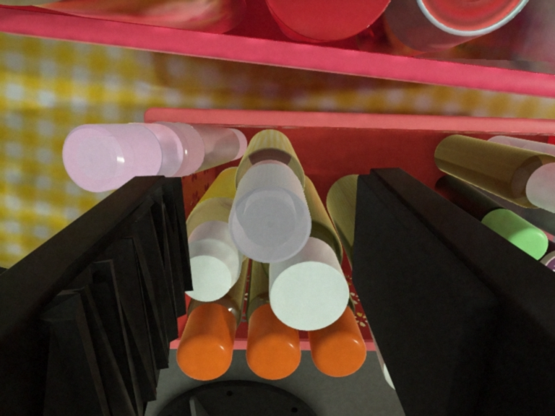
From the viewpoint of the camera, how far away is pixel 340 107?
0.761 ft

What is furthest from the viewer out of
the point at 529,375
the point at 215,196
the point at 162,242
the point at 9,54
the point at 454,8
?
the point at 9,54

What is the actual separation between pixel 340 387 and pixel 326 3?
465 millimetres

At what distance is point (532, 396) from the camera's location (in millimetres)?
30

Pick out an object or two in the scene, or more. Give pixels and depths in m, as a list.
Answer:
- brown bottle [490,172]: 0.178 m

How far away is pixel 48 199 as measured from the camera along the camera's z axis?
247 millimetres

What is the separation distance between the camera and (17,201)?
247 millimetres

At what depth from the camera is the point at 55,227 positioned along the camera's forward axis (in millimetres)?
253

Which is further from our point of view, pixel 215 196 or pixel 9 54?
pixel 9 54

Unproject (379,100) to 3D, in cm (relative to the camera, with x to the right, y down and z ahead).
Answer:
(6.7, -7.0, 23.1)

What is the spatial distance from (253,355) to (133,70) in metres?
0.187

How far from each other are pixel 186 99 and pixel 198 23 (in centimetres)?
9.7

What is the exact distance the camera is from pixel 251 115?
0.512 feet

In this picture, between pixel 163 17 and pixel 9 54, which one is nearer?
pixel 163 17

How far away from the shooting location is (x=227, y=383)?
44.4 cm

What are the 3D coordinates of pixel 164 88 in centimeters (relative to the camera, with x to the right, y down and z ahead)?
(-7.3, -7.7, 22.6)

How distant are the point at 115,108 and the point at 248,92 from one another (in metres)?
0.088

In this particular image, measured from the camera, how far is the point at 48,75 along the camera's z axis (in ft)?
0.729
